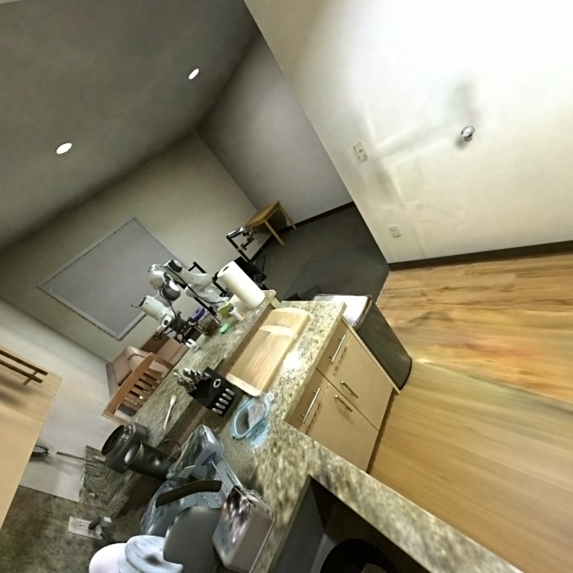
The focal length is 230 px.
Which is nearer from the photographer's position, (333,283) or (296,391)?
(296,391)

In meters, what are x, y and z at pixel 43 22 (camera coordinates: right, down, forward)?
(-1.308, -1.424, 1.259)

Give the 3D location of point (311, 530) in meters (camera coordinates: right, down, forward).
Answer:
(0.072, 0.702, 0.674)

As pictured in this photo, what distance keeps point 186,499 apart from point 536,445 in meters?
1.456

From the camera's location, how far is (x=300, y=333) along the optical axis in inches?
45.40

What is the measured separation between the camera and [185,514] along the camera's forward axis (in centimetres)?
59.8

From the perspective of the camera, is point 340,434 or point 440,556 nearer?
point 440,556

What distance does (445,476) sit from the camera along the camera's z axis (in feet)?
3.680

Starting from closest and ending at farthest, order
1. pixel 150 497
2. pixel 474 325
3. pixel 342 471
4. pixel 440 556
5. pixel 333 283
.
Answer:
pixel 440 556 → pixel 342 471 → pixel 150 497 → pixel 474 325 → pixel 333 283

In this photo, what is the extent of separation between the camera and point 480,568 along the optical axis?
15.76 inches

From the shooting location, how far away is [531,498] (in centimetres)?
93.4

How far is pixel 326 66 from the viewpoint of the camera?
4.740 feet

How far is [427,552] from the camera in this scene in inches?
17.56

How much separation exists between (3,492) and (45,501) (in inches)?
29.50

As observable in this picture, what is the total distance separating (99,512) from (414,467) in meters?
1.412

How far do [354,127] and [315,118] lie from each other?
0.981 ft

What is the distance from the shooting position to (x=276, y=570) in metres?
0.594
